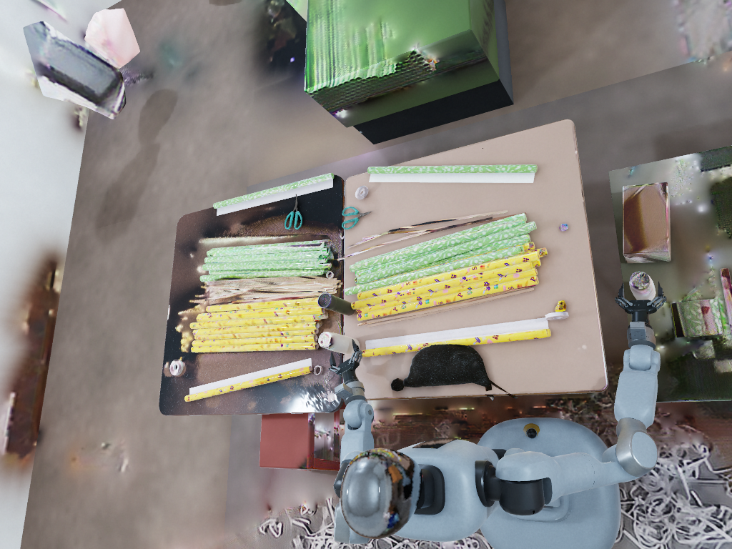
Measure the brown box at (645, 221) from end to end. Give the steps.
True span: about 26.8 cm
Opposite edges: (645, 183), (647, 262)
Apparent span = sqrt((647 - 645)^2 + (262 - 183)^2) = 79 px
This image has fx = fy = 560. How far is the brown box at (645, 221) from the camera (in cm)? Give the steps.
Distance = focal length * true span / apparent span = 560 * 26.8 / 79 = 190.0 cm
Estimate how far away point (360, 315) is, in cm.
217.9
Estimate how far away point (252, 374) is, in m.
2.417
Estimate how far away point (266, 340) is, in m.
2.391
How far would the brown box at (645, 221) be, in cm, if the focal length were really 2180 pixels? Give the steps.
Distance = focal length * true span / apparent span = 2180 * 26.8 / 79 = 739.5 cm
